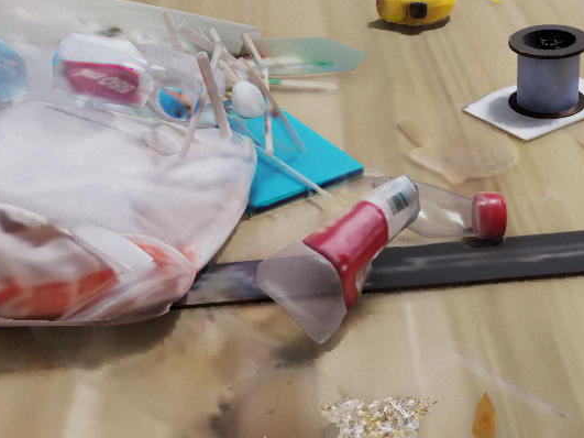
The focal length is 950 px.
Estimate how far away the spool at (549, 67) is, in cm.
88.9
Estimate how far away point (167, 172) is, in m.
0.69
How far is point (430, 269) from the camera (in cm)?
66.4
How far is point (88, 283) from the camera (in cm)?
60.3
